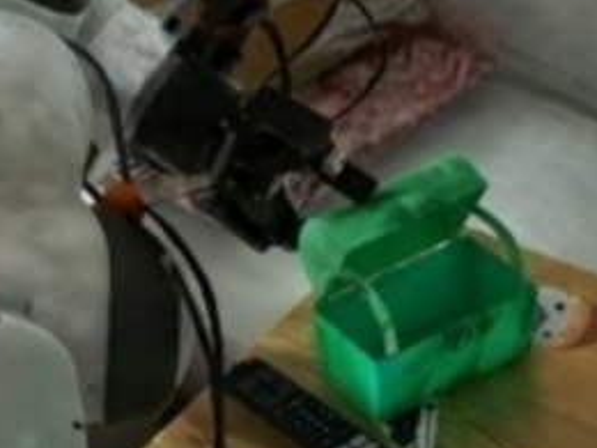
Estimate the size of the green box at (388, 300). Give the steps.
Actual span ≈ 15.0 cm
Edge pixels: (314, 335), (515, 241)
Apparent span = √((515 - 314)² + (335 - 241)²) = 222 px
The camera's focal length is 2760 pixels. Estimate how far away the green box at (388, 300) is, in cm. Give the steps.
Distance = focal length × actual span / apparent span = 2760 × 15.0 / 222 = 186.5 cm
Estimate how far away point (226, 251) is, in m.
2.892
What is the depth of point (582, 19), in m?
3.012
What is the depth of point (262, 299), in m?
2.826
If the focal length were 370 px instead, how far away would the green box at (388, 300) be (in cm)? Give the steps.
Distance = focal length × actual span / apparent span = 370 × 15.0 / 222 = 25.0 cm
